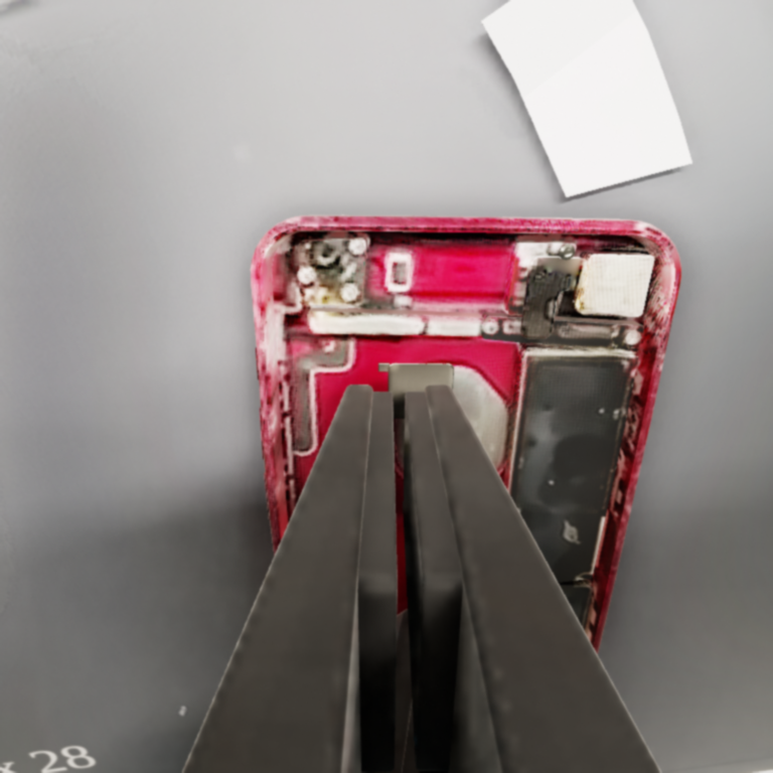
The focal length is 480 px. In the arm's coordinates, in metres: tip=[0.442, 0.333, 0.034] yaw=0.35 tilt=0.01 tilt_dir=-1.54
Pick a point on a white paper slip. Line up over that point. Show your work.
White paper slip: pixel (564, 89)
Where the gripper would land: (397, 428)
Error right in the image ≈ 0.023 m
Error up in the image ≈ 0.053 m
Image right, in the arm's axes = (cos(yaw), sin(yaw)) = (cos(0.35), sin(0.35)) = (0.939, 0.343)
Image up, in the arm's axes = (-sin(yaw), cos(yaw)) = (-0.343, 0.939)
Move = error right × image right + error up × image up = 0.023 × (0.939, 0.343) + 0.053 × (-0.343, 0.939) = (0.003, 0.058) m
New position = tip + move = (0.442, 0.333) + (0.003, 0.058) = (0.445, 0.391) m
Length of the move = √(0.003² + 0.058²) = 0.058 m
Lined up before moving (within 0.02 m)? 0.058 ≥ 0.02, so no
